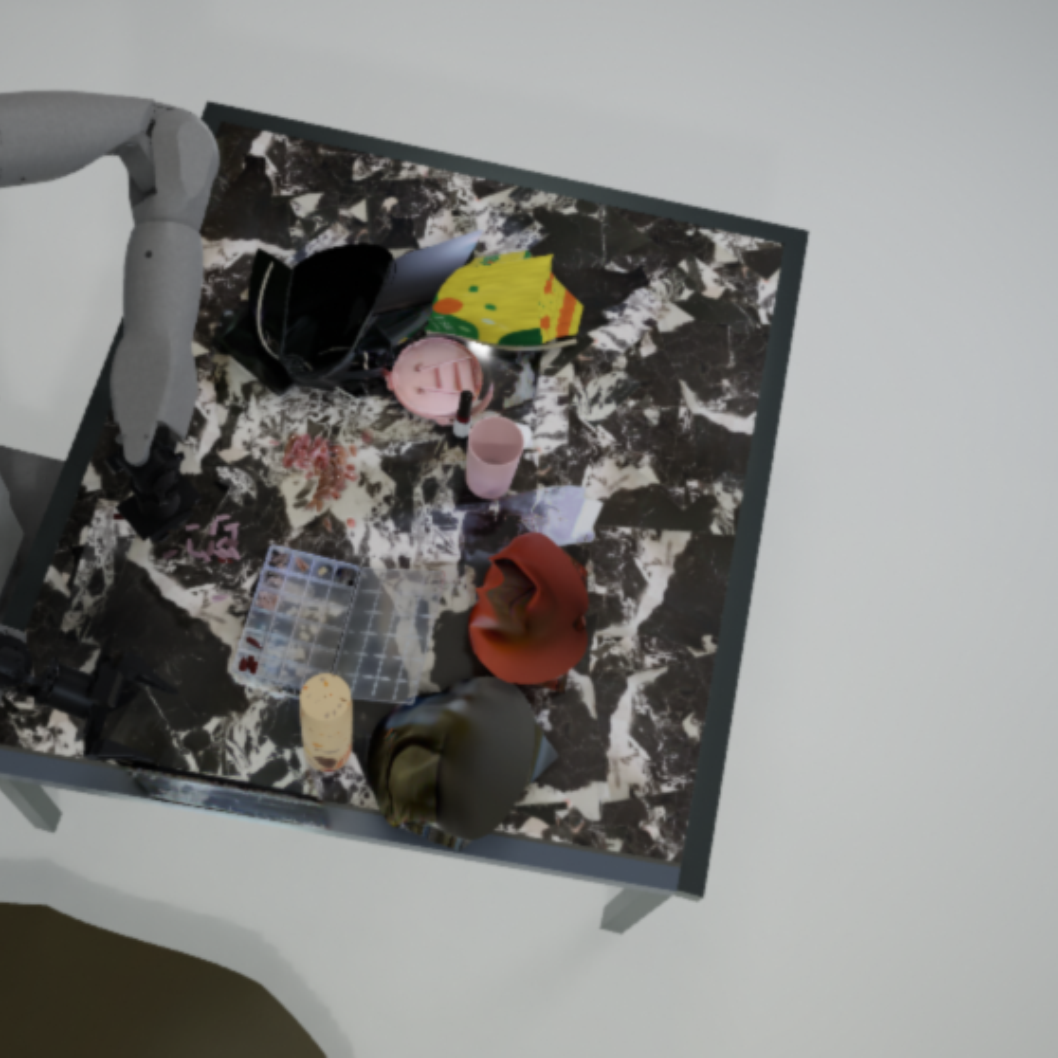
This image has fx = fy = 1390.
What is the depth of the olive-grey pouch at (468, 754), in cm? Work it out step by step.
True size ~ 24.1 cm
Opposite edges: (379, 805), (534, 717)
Size in the image = sqrt((534 - 379)**2 + (805 - 717)**2) = 178 px
Distance = focal length * true size / size in the image = 1390 * 24.1 / 178 = 188.2 cm
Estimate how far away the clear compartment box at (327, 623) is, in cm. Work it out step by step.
True size ~ 26.9 cm
Opposite edges: (250, 611), (430, 640)
Size in the image = sqrt((430 - 250)**2 + (640 - 611)**2) = 182 px
Distance = focal length * true size / size in the image = 1390 * 26.9 / 182 = 205.4 cm
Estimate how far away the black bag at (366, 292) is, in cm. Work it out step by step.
True size ~ 22.1 cm
Opposite edges: (362, 242), (374, 378)
Size in the image = sqrt((374 - 362)**2 + (378 - 242)**2) = 137 px
Distance = focal length * true size / size in the image = 1390 * 22.1 / 137 = 224.2 cm
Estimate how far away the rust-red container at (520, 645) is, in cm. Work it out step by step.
True size ~ 14.9 cm
Opposite edges: (479, 598), (583, 619)
Size in the image = sqrt((583 - 479)**2 + (619 - 598)**2) = 106 px
Distance = focal length * true size / size in the image = 1390 * 14.9 / 106 = 195.4 cm
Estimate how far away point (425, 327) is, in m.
2.186
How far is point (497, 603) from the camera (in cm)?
197.2
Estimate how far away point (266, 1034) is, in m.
2.070
